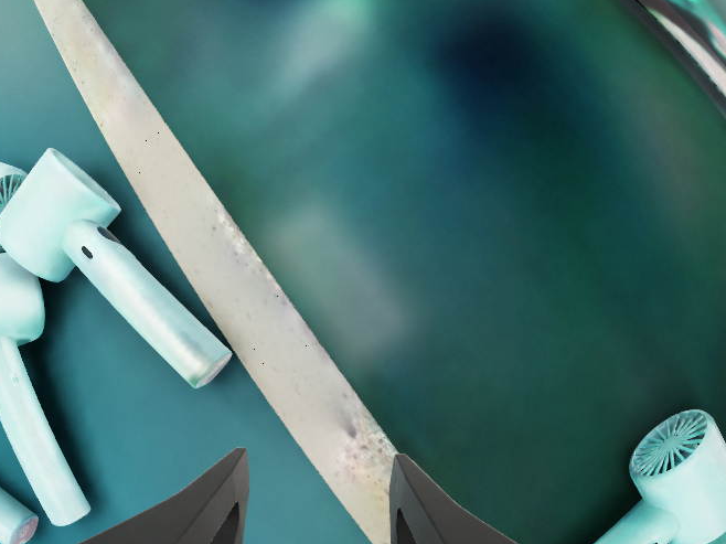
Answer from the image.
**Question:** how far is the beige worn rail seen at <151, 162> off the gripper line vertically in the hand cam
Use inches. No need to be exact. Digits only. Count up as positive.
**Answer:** +3

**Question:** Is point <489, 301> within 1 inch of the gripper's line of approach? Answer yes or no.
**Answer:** no

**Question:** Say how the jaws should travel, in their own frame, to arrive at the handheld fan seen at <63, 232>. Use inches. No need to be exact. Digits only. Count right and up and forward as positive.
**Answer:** [-5, +2, +4]

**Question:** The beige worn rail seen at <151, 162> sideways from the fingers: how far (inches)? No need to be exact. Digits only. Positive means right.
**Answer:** -4

